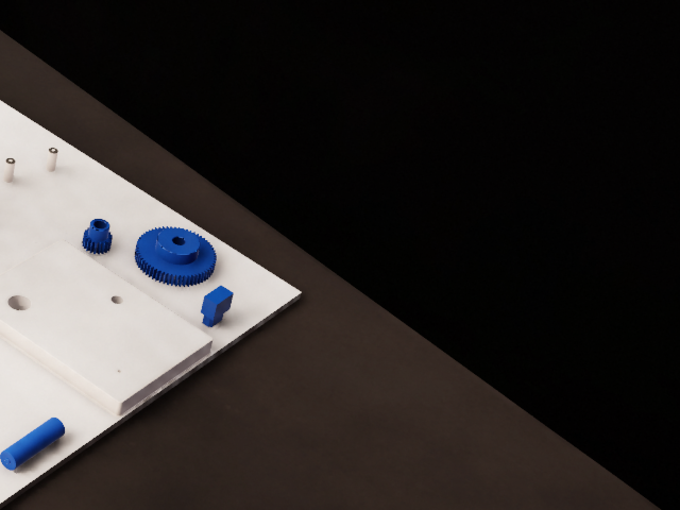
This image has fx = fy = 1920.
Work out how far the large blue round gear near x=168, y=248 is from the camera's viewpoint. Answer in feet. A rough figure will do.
The camera sees the large blue round gear near x=168, y=248 at a depth of 5 ft.
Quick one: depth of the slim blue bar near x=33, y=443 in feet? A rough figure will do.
The z-distance from the camera to the slim blue bar near x=33, y=443 is 4 ft.
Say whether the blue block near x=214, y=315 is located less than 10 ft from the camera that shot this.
yes
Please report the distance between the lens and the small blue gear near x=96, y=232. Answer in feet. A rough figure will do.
By my estimate, the small blue gear near x=96, y=232 is 5 ft from the camera.
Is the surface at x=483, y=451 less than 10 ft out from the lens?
yes
